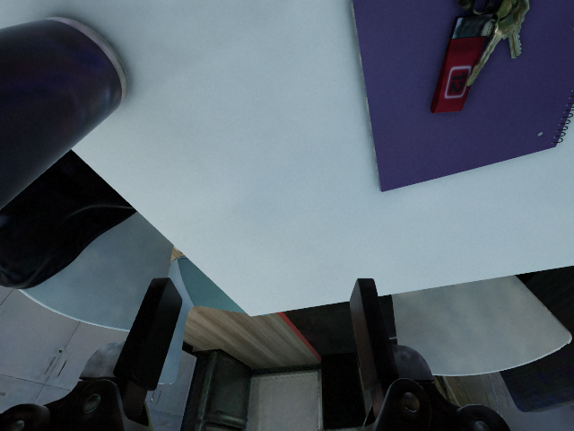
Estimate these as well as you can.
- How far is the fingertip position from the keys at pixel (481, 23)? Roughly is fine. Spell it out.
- Twenty-seven centimetres
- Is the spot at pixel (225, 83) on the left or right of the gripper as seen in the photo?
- Left
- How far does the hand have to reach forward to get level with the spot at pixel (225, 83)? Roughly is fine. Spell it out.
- Twenty-two centimetres
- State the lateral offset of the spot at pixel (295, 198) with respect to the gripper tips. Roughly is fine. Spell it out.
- Right by two centimetres
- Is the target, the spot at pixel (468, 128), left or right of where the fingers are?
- Right
